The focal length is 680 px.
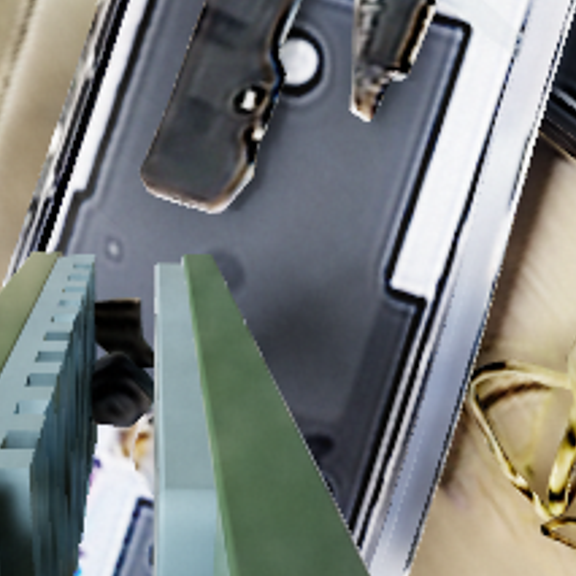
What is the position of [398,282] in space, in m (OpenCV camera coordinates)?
(0.018, -0.001, 0.124)

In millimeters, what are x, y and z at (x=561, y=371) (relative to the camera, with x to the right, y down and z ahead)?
(50, 16, 142)

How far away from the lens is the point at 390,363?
123 mm

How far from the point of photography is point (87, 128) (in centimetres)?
11.5

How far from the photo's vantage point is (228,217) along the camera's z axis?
0.119 metres

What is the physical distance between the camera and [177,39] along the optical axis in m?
0.118

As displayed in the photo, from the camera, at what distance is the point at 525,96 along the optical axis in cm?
12.6

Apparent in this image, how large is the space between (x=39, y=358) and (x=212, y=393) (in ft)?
0.047

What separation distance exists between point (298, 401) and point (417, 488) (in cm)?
2.4

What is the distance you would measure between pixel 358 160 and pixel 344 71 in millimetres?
16

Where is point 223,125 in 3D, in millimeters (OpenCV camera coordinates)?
(-12, -27, 115)

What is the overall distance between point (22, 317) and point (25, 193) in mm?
79

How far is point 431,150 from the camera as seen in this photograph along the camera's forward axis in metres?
0.126

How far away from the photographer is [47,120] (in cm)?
12.8

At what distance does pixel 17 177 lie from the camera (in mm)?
126

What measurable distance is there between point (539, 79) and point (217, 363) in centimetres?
9.5

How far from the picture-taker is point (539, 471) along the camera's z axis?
0.142 m
